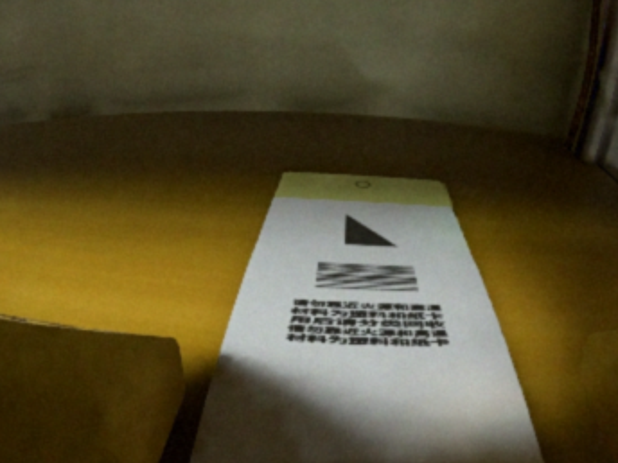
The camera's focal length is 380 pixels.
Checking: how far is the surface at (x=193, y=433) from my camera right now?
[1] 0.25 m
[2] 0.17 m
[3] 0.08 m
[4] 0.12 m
3

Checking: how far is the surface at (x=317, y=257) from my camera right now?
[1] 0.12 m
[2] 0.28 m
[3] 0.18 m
1

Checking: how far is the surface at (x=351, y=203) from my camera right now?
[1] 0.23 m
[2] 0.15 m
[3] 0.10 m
2

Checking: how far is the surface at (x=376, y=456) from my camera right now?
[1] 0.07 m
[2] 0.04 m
1

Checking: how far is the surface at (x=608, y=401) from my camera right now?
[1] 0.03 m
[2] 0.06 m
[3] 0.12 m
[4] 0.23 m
2

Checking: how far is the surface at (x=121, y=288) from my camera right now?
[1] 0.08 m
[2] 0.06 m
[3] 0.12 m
3

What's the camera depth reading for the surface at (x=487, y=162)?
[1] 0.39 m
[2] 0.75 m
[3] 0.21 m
3

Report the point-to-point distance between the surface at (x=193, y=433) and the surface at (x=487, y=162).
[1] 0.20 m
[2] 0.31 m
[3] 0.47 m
1

